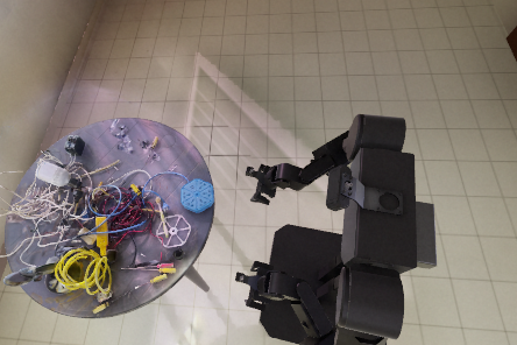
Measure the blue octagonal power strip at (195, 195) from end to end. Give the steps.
Actual span ≈ 14.7 cm
Endpoints: (180, 195), (214, 195)
Span in pixels = 214 - 180 = 34 px
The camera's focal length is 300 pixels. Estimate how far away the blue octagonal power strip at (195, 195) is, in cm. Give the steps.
Depth = focal length * actual span / span in pixels = 300 * 14.7 / 34 = 129.7 cm
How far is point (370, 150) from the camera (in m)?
0.681
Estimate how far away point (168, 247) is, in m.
1.222
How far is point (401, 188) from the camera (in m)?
0.636
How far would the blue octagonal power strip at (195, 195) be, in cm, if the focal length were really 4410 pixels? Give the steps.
Depth = focal length * actual span / span in pixels = 4410 * 14.7 / 34 = 1906.7 cm
